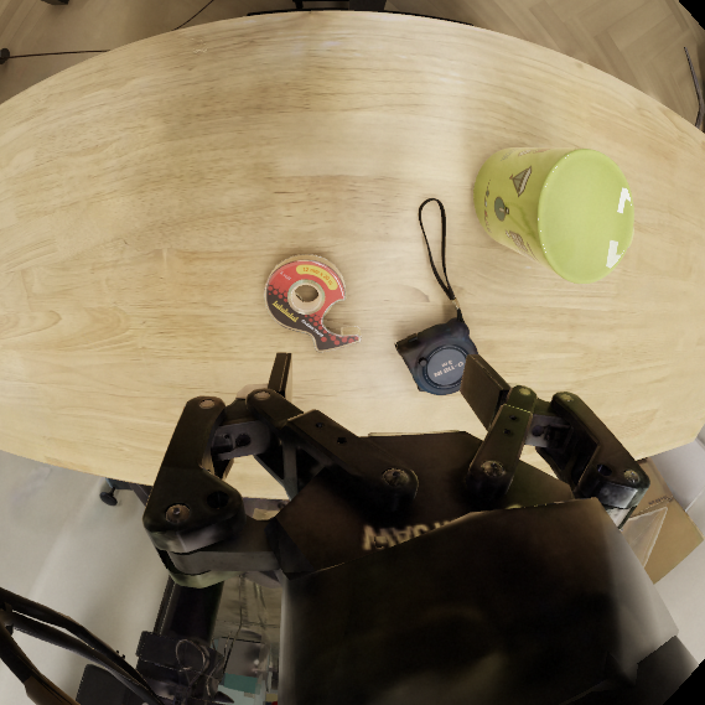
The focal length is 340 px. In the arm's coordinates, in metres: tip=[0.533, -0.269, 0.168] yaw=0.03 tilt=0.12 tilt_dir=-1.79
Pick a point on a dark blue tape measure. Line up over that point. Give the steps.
Dark blue tape measure: pixel (441, 354)
Where the gripper would land: (359, 285)
Error right in the picture ≈ 0.069 m
Error up in the picture ≈ -0.045 m
Picture right, in the arm's axes = (cos(yaw), sin(yaw)) = (cos(0.03), sin(0.03)) = (1.000, 0.030)
Picture up, in the arm's axes = (-sin(yaw), cos(yaw)) = (-0.030, 1.000)
Move = error right * picture right + error up * picture up = 0.069 * (1.000, 0.030) + (-0.045) * (-0.030, 1.000) = (0.070, -0.043) m
Goal = tip + move = (0.533, -0.269) + (0.070, -0.043) = (0.603, -0.312) m
Distance to move = sqrt(0.070^2 + (-0.043)^2) = 0.082 m
Lined up already (within 0.02 m)? 0.082 >= 0.02, so no
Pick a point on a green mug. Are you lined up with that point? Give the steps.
Green mug: pixel (537, 196)
Where the gripper would land: (359, 285)
Error right in the picture ≈ 0.089 m
Error up in the picture ≈ 0.091 m
Picture right, in the arm's axes = (cos(yaw), sin(yaw)) = (cos(0.03), sin(0.03)) = (1.000, 0.030)
Picture up, in the arm's axes = (-sin(yaw), cos(yaw)) = (-0.030, 1.000)
Move = error right * picture right + error up * picture up = 0.089 * (1.000, 0.030) + 0.091 * (-0.030, 1.000) = (0.086, 0.094) m
Goal = tip + move = (0.533, -0.269) + (0.086, 0.094) = (0.619, -0.175) m
Distance to move = sqrt(0.086^2 + 0.094^2) = 0.127 m
Lined up (within 0.02 m)? 0.127 >= 0.02, so no
